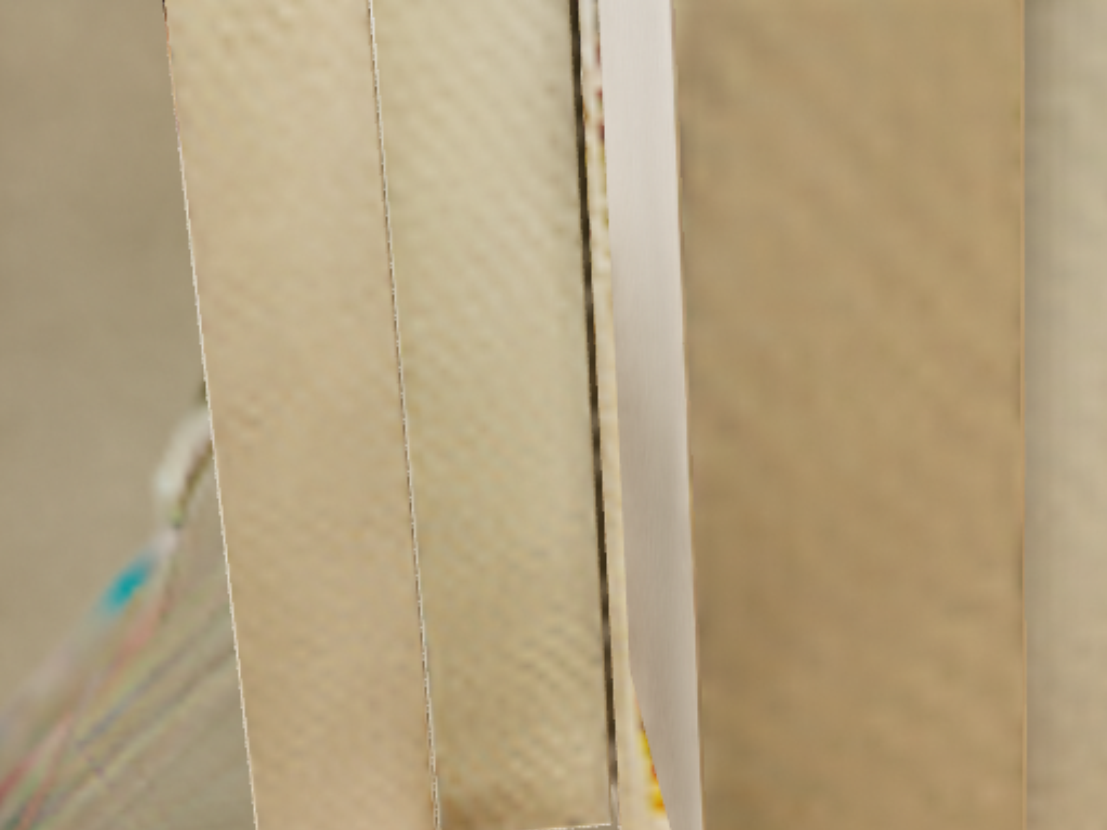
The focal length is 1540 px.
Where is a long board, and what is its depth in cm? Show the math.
Pixel: (304, 317)
Edges: (210, 426), (402, 408)
Apparent size = sqrt((402 - 210)^2 + (426 - 408)^2) = 193 px
Physical size: about 2.9 cm
Distance from the camera = focal length * physical size / apparent size = 1540 * 2.9 / 193 = 23.1 cm
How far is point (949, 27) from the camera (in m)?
0.123
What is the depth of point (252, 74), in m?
0.222
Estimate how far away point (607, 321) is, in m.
0.235
